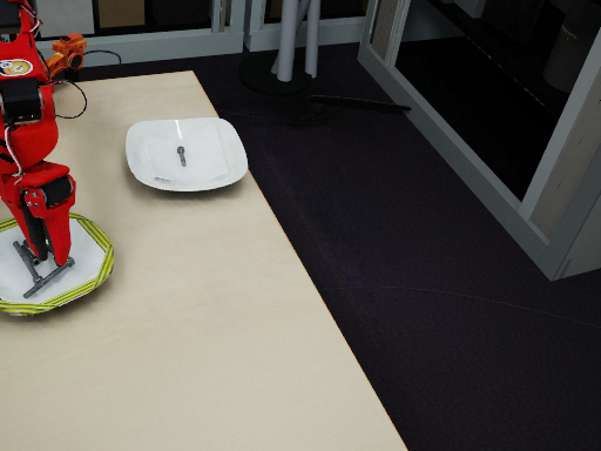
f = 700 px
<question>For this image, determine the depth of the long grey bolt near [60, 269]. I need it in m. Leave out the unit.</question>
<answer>0.720</answer>
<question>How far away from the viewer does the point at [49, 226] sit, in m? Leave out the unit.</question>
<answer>0.677</answer>
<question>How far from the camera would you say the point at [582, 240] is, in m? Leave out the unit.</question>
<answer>1.809</answer>
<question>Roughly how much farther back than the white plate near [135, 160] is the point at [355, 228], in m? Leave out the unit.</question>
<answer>1.095</answer>
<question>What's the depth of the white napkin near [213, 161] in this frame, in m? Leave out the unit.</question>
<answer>0.894</answer>
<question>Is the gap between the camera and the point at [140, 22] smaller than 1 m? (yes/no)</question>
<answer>No</answer>
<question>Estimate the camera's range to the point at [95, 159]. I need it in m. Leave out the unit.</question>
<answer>0.886</answer>
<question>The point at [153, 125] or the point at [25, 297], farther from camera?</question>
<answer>point at [153, 125]</answer>
